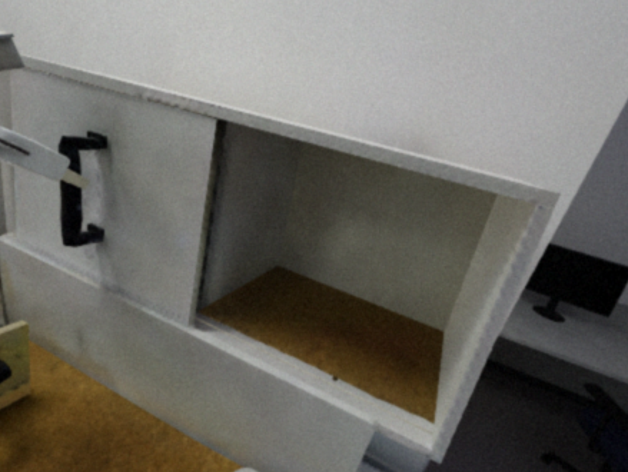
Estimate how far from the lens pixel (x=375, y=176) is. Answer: Approximately 779mm.
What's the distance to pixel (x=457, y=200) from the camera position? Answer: 715mm.
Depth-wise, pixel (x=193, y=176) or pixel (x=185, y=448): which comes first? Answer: Pixel (x=193, y=176) is closest.
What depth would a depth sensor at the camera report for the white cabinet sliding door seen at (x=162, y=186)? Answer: Maybe 575mm.
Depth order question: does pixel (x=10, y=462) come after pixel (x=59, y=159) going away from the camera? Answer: yep
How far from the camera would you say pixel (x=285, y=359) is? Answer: It's about 590mm away.
